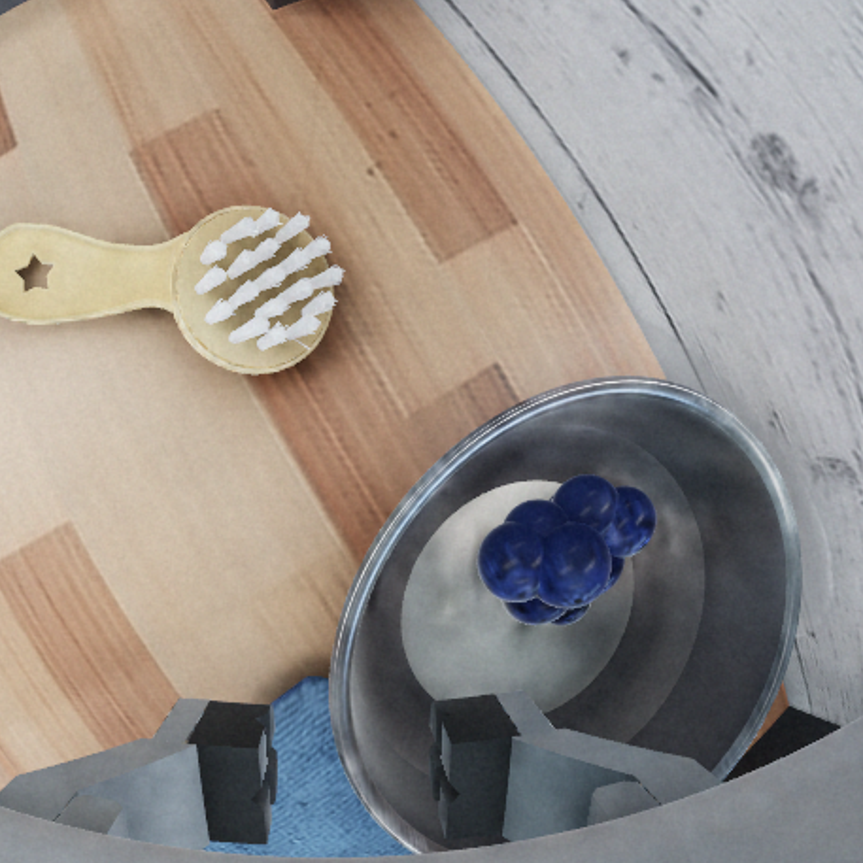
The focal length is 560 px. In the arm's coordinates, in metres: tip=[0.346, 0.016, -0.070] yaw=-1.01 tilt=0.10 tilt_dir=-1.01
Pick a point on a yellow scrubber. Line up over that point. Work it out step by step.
Yellow scrubber: pixel (223, 265)
Spot straight below the gripper: (346, 713)
Error right in the image ≈ -0.023 m
Error up in the image ≈ 0.090 m
Image right, in the arm's axes = (cos(yaw), sin(yaw)) = (cos(-1.01), sin(-1.01)) = (0.532, -0.847)
Image up, in the arm's axes = (-sin(yaw), cos(yaw)) = (0.847, 0.532)
Move = error right × image right + error up × image up = -0.023 × (0.532, -0.847) + 0.090 × (0.847, 0.532) = (0.064, 0.067) m
Goal = tip + move = (0.346, 0.016) + (0.064, 0.067) = (0.410, 0.083) m
Length of the move = √(0.064² + 0.067²) = 0.093 m
Lined up already (within 0.02 m)? 0.093 ≥ 0.02, so no
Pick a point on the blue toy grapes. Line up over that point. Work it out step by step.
Blue toy grapes: pixel (544, 575)
Spot straight below the gripper: (346, 713)
Error right in the image ≈ 0.044 m
Error up in the image ≈ 0.020 m
Image right, in the arm's axes = (cos(yaw), sin(yaw)) = (cos(-1.01), sin(-1.01)) = (0.532, -0.847)
Image up, in the arm's axes = (-sin(yaw), cos(yaw)) = (0.847, 0.532)
Move = error right × image right + error up × image up = 0.044 × (0.532, -0.847) + 0.020 × (0.847, 0.532) = (0.040, -0.027) m
Goal = tip + move = (0.346, 0.016) + (0.040, -0.027) = (0.386, -0.011) m
Length of the move = √(0.040² + (-0.027)²) = 0.048 m
Lined up already (within 0.02 m)? 0.048 ≥ 0.02, so no
